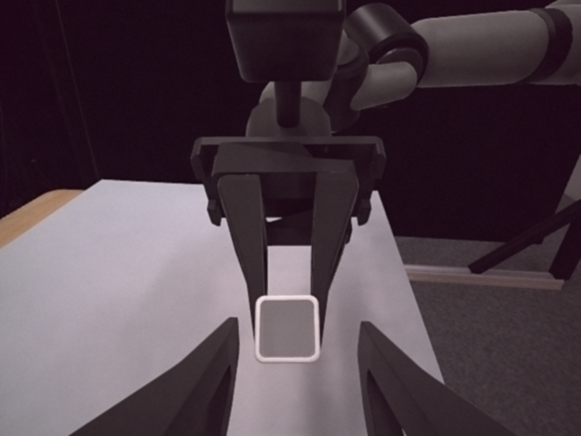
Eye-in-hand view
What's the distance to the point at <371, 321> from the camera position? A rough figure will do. 33 cm
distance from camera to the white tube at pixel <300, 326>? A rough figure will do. 12 cm
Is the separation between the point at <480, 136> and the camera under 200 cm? yes
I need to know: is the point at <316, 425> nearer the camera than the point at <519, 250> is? yes
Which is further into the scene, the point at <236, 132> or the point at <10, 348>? the point at <236, 132>
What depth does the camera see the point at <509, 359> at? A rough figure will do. 103 cm
